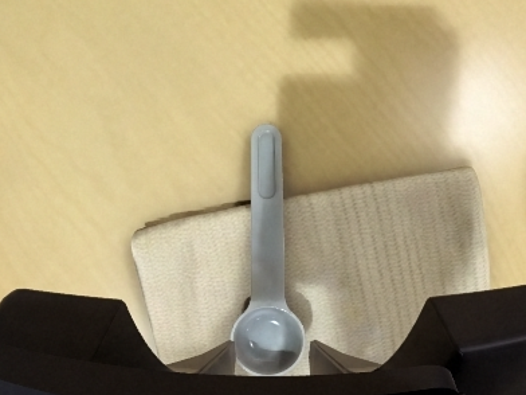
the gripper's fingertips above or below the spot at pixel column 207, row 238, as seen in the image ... below
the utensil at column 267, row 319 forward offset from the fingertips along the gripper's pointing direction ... 5.5 cm
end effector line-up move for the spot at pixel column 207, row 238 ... 3.8 cm to the left; 0.0 cm up
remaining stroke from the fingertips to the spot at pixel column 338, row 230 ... 8.5 cm
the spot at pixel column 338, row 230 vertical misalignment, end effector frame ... 0.4 cm up
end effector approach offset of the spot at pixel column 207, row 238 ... 8.0 cm
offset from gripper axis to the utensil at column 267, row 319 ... 0.1 cm to the left; 4.1 cm down
